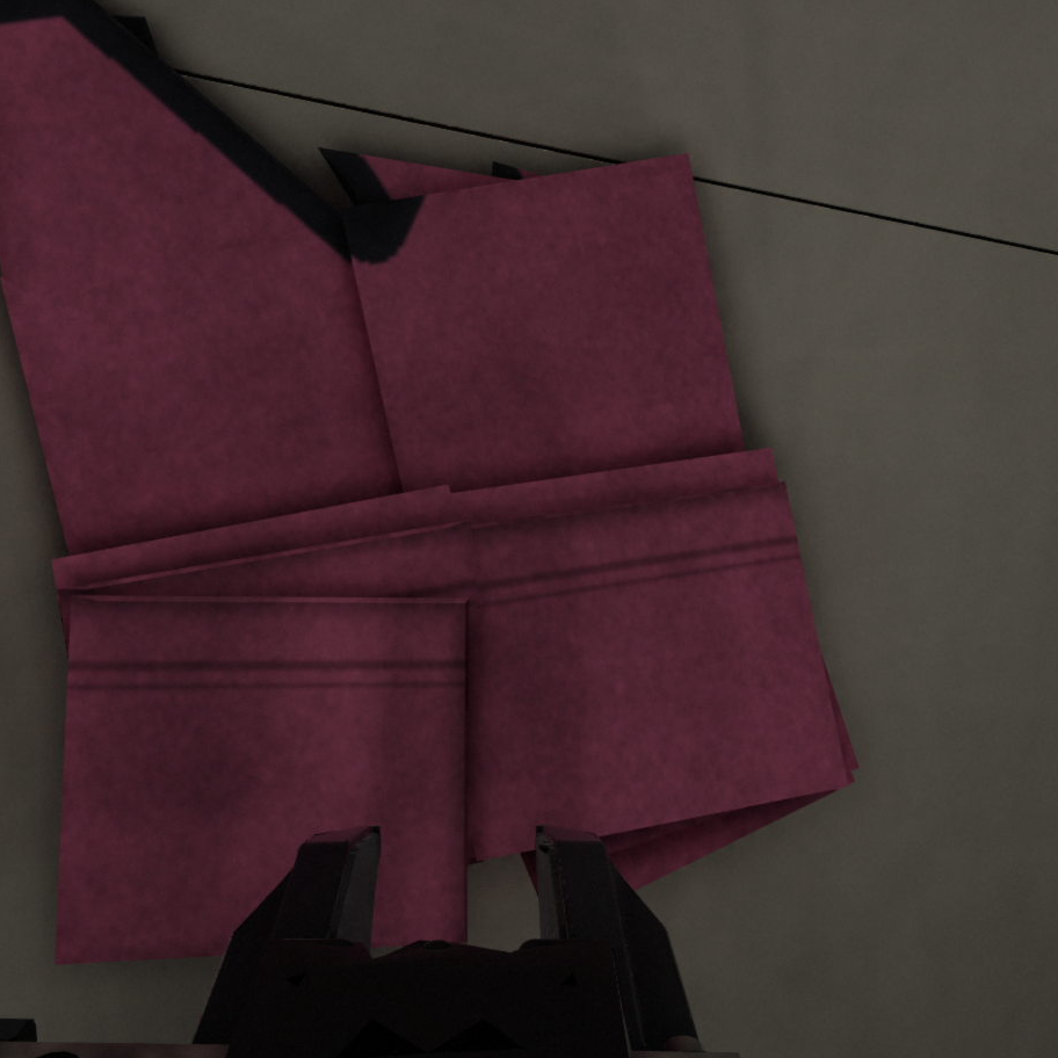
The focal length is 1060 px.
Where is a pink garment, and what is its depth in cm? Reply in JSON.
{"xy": [281, 571], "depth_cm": 23.4}
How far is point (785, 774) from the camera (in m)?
0.248
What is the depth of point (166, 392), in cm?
24.8
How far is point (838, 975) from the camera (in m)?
0.308
